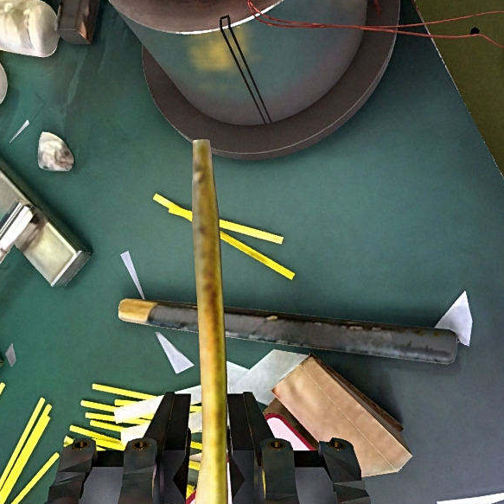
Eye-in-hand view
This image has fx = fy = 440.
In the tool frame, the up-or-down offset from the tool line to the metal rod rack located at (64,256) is 6.4 centimeters up.
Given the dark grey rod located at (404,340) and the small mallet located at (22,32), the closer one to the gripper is the dark grey rod.
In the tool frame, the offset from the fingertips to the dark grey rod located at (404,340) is 13.7 centimeters to the right, 1.1 centimeters up and 10.4 centimeters forward.
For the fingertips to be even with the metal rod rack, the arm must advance 19.7 centimeters.
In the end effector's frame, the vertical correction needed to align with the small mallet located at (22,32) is 26.6 centimeters up.
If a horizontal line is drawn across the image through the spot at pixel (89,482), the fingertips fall above it.
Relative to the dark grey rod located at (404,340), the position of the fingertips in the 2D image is lower.
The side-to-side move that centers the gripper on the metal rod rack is 13.0 centimeters to the left.
